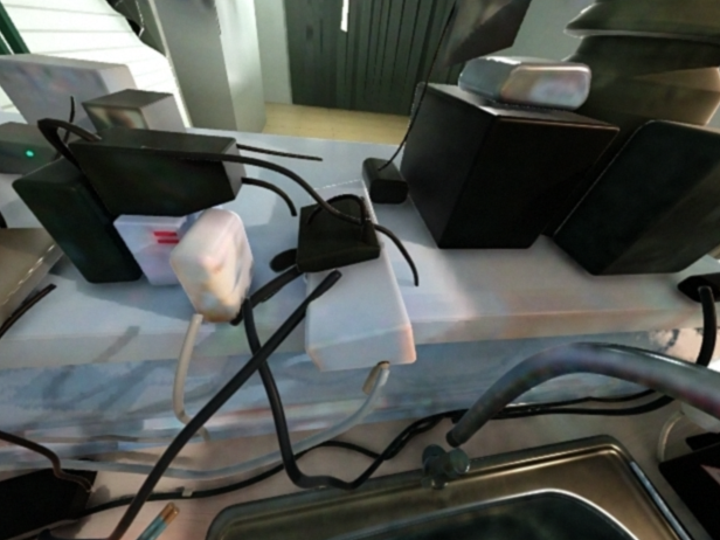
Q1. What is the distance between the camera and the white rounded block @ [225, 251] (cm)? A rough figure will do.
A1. around 15 cm

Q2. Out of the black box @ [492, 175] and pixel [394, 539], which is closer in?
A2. the black box @ [492, 175]

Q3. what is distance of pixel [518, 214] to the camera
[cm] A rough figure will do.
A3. around 26 cm

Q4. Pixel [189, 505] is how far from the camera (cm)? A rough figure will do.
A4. around 29 cm

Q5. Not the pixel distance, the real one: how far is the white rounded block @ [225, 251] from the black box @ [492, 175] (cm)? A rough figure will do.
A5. around 23 cm

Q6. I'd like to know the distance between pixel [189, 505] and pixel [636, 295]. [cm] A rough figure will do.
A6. around 56 cm

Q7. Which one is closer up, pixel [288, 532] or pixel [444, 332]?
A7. pixel [444, 332]

